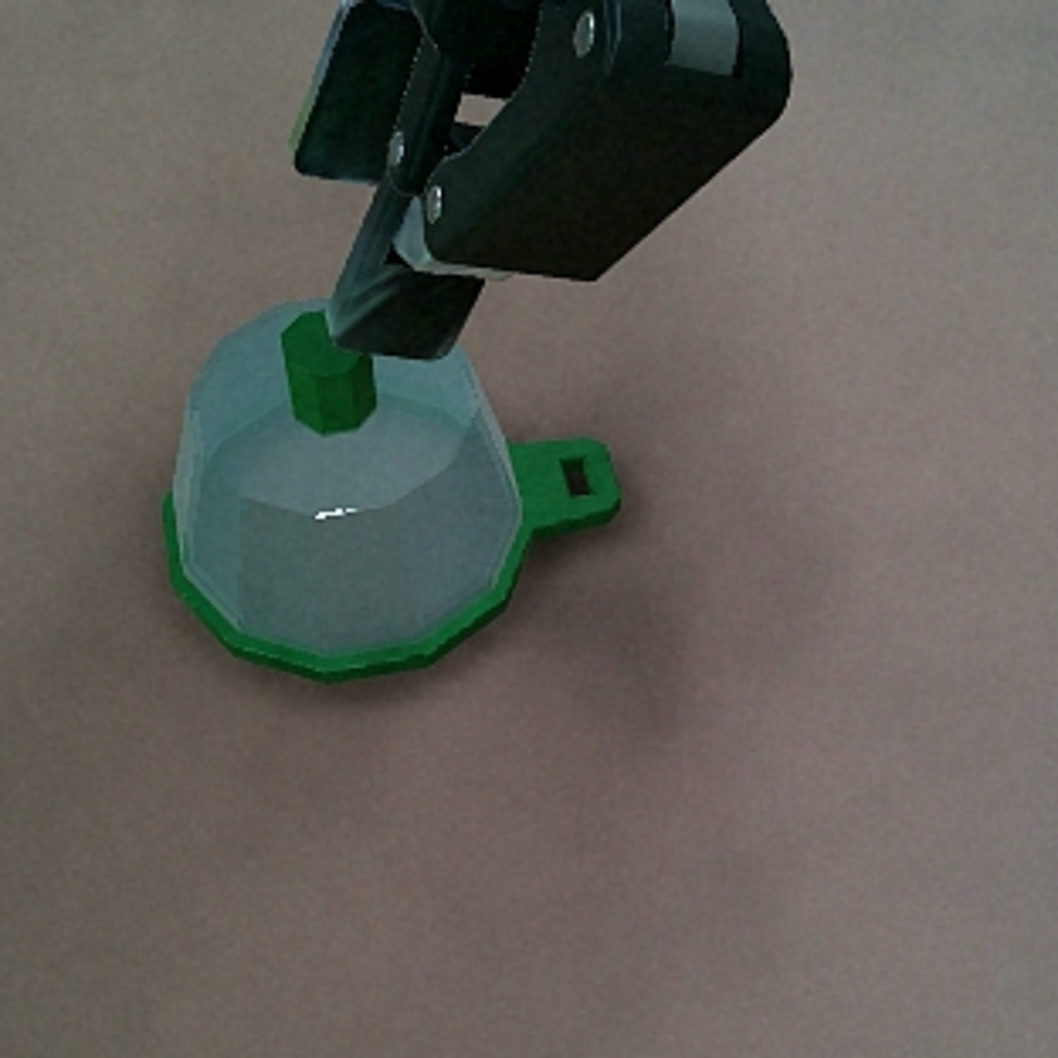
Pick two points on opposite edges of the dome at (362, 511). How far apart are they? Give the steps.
True span ≈ 7.5 cm
Edge pixels: (189, 393), (504, 608)
Span in pixels = √((504 − 189)² + (608 − 393)²) = 381 px
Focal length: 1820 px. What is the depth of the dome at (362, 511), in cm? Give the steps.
Depth = focal length × true span / span in pixels = 1820 × 7.5 / 381 = 35.8 cm
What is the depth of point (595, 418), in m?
0.405
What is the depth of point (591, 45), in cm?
21.9
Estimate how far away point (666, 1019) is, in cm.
32.7
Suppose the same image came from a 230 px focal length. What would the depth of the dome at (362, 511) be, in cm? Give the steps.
Depth = focal length × true span / span in pixels = 230 × 7.5 / 381 = 4.5 cm
